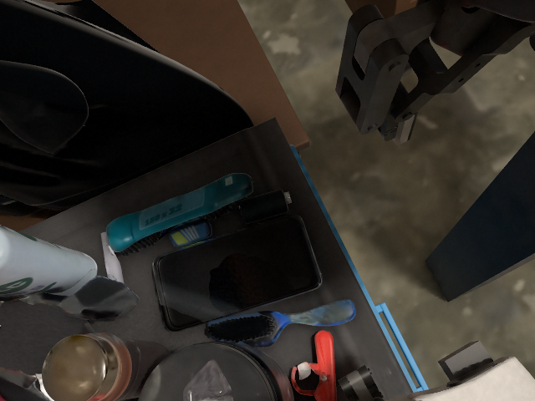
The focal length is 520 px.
What's the z-distance of the teal long brush at <133, 233> from the camera, in m? -> around 0.555 m
So how long's the black phone, in m? -> around 0.172 m
depth of the black phone
I need it in m. -> around 0.565 m
what's the real distance the black phone at <207, 268> to the teal long brush at <133, 233>
I need it in m. -> around 0.087 m
